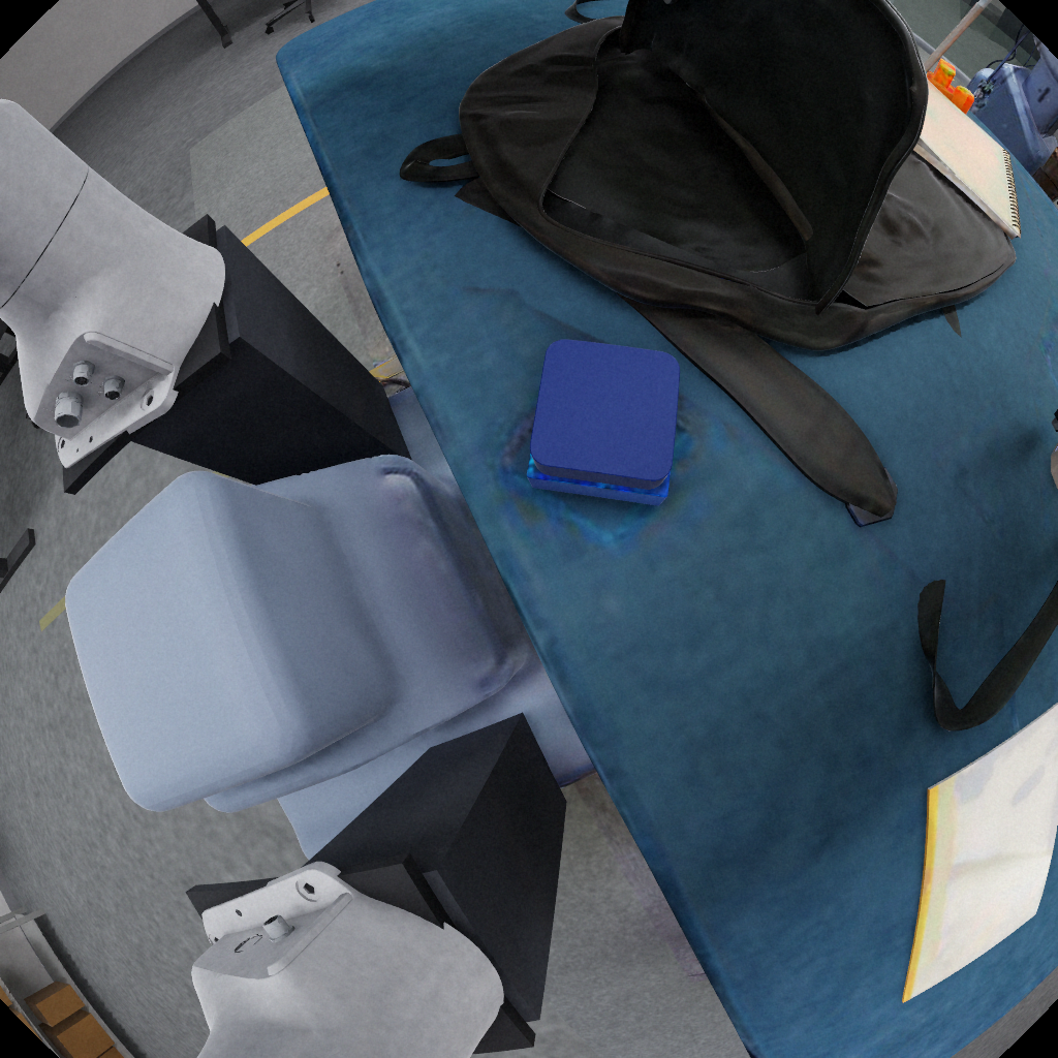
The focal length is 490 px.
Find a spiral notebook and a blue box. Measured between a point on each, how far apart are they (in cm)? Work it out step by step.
Spiral notebook: pixel (927, 148), depth ≈ 20.7 cm
Blue box: pixel (590, 397), depth ≈ 19.9 cm
Offset across the image ≈ 38.2 cm
Depth offset = 20.7 − 19.9 = 0.8 cm
Total distance = √(offset across the image² + depth offset²) = √(38.2² + 0.8²) = 38.2 cm
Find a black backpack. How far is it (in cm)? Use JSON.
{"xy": [733, 184], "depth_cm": 24.0}
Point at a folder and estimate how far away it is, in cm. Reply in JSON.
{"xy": [971, 856], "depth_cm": 17.3}
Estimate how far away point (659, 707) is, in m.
0.219
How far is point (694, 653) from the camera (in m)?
0.220
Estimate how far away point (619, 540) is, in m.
0.231
